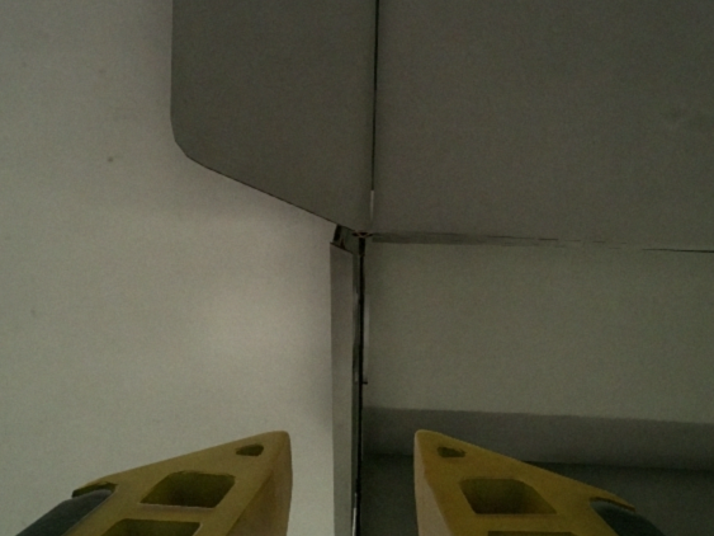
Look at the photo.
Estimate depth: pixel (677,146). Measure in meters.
Roughly 0.087 m from the viewpoint.

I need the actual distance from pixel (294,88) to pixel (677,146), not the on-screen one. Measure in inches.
I get 3.0 in.

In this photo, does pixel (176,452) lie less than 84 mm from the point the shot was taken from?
No

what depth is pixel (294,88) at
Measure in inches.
About 3.4 in from the camera.

